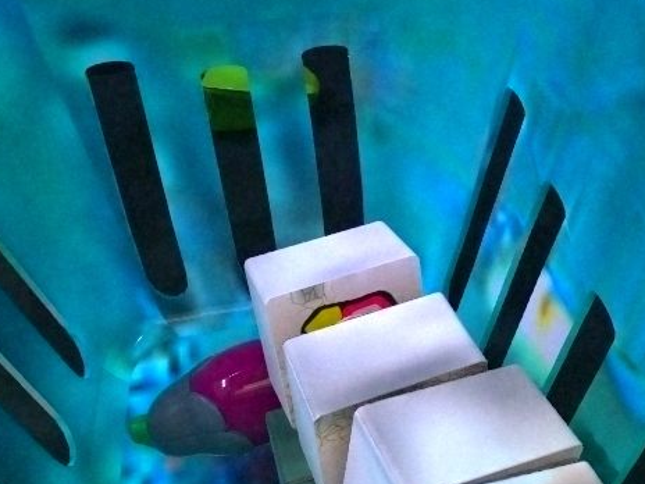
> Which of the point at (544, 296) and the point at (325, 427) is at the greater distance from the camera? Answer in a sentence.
Of the point at (544, 296) and the point at (325, 427), the more distant from the viewpoint is the point at (544, 296).
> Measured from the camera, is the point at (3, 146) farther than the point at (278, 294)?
Yes.
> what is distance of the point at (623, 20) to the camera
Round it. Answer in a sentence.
The camera is separated from the point at (623, 20) by 0.16m.
